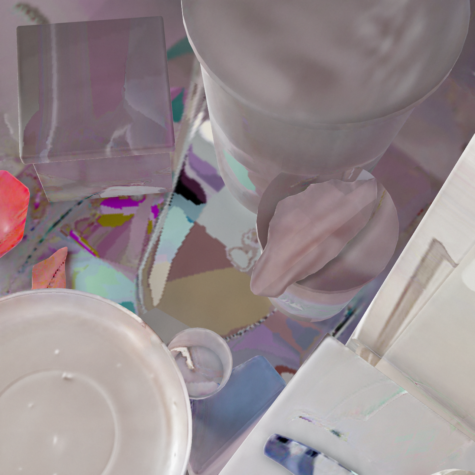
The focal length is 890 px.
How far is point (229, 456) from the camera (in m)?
1.38
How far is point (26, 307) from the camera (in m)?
1.20
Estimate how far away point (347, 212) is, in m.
1.35
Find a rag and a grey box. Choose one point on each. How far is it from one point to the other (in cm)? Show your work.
Rag: at (301, 238), depth ≈ 132.7 cm
Grey box: at (92, 148), depth ≈ 143.6 cm
Gap in the image plane ≈ 35.8 cm
Depth gap = 143.6 - 132.7 = 10.9 cm
Distance = sqrt(gap in the image plane^2 + depth gap^2) = sqrt(35.8^2 + 10.9^2) = 37.4 cm
